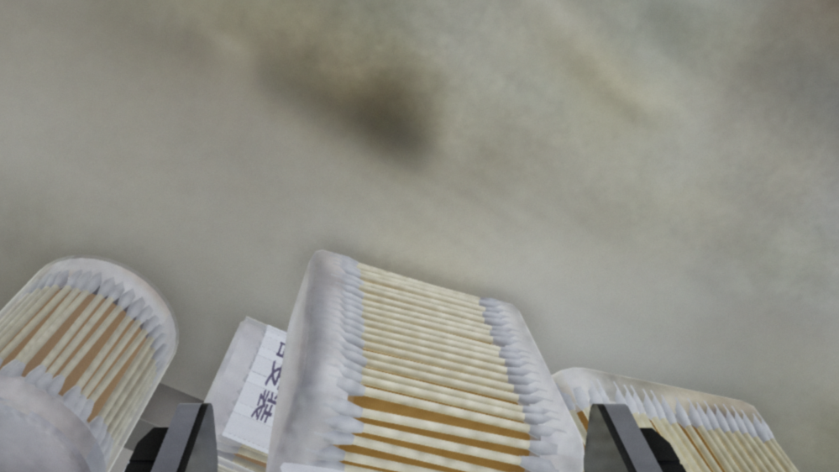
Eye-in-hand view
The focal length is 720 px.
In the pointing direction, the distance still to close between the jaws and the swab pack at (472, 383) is 29 mm.
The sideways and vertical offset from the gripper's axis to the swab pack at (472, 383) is 21 mm to the right and 11 mm down.
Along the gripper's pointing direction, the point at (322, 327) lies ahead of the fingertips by 32 mm.
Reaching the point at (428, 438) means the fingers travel 7 mm to the right, 10 mm down and 5 mm forward.
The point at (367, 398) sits 14 mm from the gripper's fingertips.
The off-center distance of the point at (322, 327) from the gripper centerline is 20 mm to the left.
